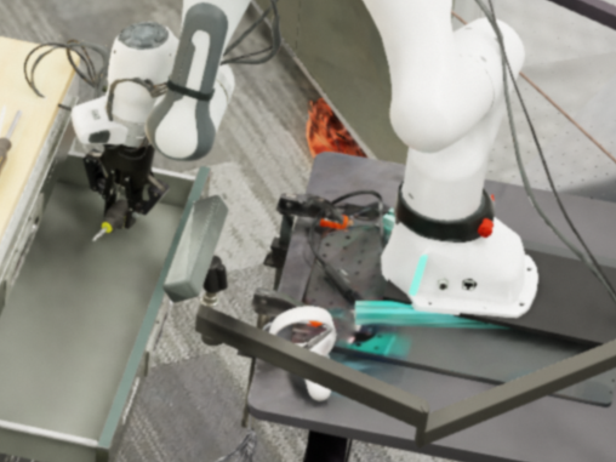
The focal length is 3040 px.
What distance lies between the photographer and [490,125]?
416.3 cm

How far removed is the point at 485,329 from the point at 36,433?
65.0cm

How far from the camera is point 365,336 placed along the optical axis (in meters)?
4.252

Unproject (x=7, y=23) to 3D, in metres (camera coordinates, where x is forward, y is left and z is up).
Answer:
(6.075, 0.598, 0.413)

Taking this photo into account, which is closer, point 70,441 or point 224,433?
point 70,441

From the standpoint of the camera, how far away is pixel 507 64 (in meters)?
4.111

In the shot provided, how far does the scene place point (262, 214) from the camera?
5701mm

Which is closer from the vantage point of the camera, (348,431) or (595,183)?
(348,431)

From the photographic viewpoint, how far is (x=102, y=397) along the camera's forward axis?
169.67 inches

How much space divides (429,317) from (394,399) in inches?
22.53

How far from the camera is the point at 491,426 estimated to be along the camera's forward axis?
4150mm

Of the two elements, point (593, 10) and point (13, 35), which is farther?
point (13, 35)

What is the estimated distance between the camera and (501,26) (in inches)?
163.72

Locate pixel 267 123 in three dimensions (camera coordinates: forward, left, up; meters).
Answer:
(5.913, 0.079, 0.209)

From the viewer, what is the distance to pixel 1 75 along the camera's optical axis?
451.6 centimetres

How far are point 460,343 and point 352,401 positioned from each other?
19.9 centimetres

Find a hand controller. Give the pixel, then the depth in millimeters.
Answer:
[324, 347], 4159 millimeters

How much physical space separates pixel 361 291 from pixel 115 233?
460 millimetres
